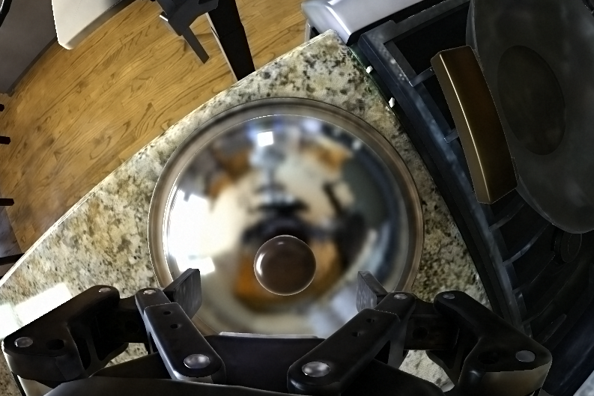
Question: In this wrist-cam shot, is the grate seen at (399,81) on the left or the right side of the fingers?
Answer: right

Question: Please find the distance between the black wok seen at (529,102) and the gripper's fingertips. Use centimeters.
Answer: 29.4 cm

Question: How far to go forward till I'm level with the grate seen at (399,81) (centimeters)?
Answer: 7.6 cm

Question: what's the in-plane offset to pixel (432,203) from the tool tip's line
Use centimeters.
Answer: right 14.4 cm, up 3.3 cm

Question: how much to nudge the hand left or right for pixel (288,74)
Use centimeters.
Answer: right 0.3 cm

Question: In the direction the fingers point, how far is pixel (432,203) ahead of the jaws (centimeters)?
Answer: 10.2 cm

